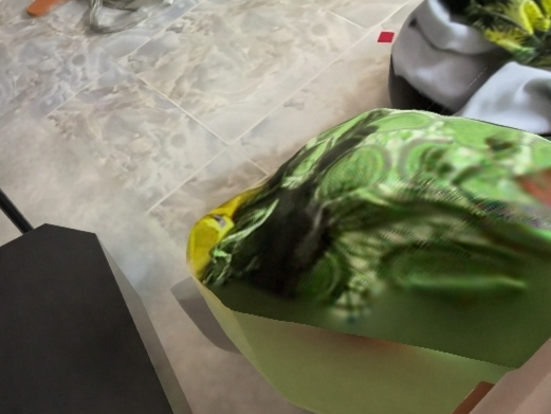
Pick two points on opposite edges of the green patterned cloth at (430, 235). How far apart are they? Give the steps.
Physical size ≈ 40.4 cm
Opposite edges: (260, 372), (550, 141)
Size in pixels = sqrt((550 - 260)^2 + (372 - 141)^2) = 371 px
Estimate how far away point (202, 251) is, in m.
0.747
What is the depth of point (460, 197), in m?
0.577
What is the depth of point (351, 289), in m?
0.574
